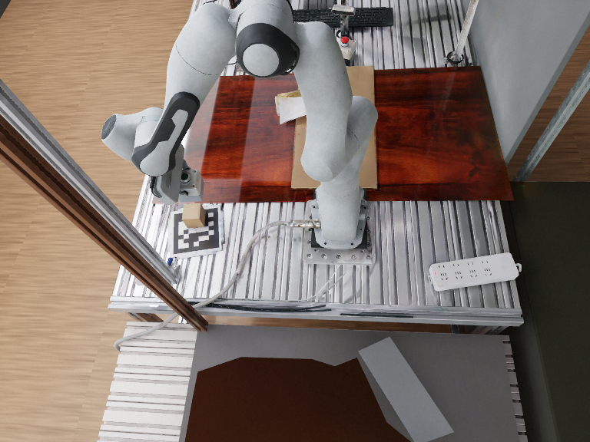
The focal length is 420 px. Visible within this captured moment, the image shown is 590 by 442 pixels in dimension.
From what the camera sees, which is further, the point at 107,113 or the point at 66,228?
the point at 107,113

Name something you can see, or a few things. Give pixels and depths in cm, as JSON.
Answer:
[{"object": "small block", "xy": [197, 220], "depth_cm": 135.4}, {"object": "black keyboard", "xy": [383, 15], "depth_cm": 179.6}, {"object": "white power strip", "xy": [493, 272], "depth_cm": 121.0}, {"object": "marker board", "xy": [205, 244], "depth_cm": 136.5}]

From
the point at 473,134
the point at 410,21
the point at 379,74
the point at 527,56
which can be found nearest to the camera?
the point at 527,56

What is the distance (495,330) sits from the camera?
1309 millimetres

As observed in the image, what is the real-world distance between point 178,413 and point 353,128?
94.4cm

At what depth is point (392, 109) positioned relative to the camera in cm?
157.1

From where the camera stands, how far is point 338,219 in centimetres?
123.7

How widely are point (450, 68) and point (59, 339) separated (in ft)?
6.974

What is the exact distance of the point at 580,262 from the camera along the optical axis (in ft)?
4.244

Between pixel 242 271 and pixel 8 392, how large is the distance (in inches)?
57.18

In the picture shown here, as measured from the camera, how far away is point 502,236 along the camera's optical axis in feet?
4.239

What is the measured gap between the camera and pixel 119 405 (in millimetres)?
1252

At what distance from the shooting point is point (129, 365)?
1318 millimetres

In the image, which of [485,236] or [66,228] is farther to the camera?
[66,228]

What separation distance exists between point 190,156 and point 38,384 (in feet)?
4.366

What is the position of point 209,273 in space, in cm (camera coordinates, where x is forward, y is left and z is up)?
(132.0, 26.6, -16.4)

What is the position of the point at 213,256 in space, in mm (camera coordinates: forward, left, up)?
(1360, 260, -114)

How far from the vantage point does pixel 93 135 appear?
8.734ft
